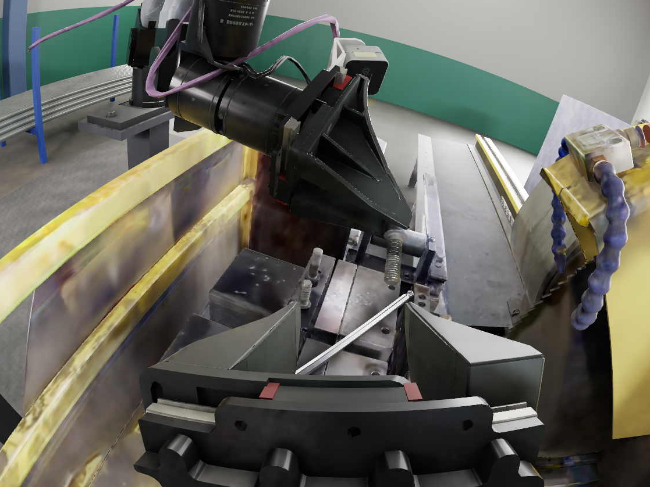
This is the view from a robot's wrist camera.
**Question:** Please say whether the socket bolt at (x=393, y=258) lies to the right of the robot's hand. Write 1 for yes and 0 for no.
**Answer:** 1

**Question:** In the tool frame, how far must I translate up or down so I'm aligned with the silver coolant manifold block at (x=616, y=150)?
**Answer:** up by 0.095 m

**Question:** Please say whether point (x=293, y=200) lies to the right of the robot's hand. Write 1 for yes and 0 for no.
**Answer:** 0

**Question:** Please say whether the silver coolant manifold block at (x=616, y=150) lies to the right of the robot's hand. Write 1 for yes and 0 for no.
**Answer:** 1

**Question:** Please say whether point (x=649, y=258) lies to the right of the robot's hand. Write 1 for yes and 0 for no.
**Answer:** 1

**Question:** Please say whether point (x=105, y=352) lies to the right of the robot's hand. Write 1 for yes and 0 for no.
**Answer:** 0

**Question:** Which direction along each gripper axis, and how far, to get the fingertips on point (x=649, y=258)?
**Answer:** right by 0.194 m; up by 0.026 m; forward by 0.021 m

